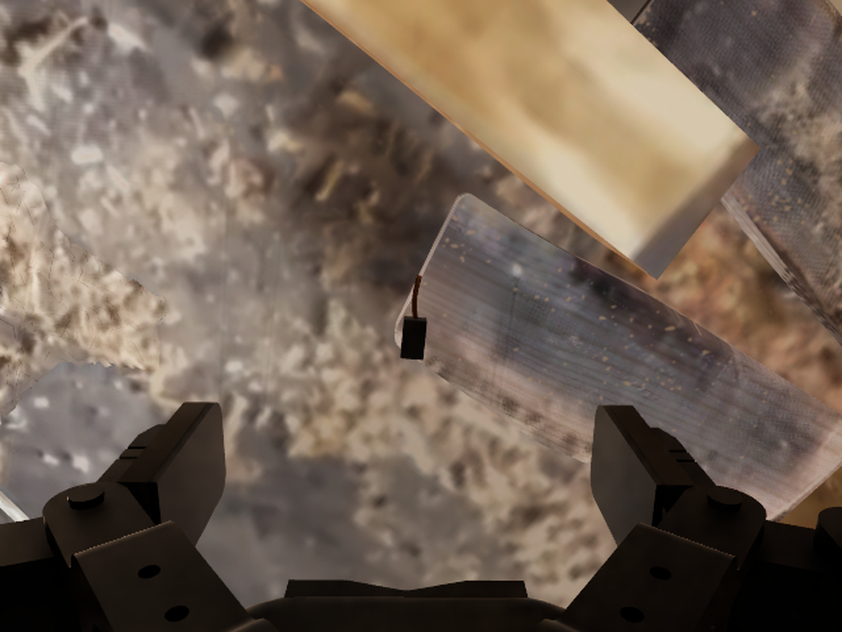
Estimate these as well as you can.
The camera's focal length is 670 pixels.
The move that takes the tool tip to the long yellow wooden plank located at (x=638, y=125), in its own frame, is 0.05 meters right, 0.07 meters up and 0.02 meters forward.
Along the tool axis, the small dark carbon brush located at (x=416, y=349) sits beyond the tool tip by 0.08 meters.
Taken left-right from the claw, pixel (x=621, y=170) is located 0.05 meters right.
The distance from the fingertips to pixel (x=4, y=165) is 0.18 meters.
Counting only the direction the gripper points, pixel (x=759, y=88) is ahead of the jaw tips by 0.09 meters.
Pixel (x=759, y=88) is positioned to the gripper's right.
